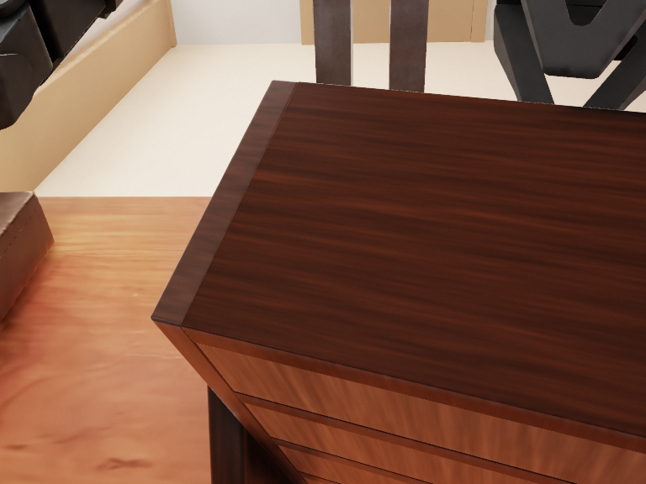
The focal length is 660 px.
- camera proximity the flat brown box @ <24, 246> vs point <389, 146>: Point <389, 146>
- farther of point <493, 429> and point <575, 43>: Point <575, 43>
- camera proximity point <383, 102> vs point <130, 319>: Point <383, 102>
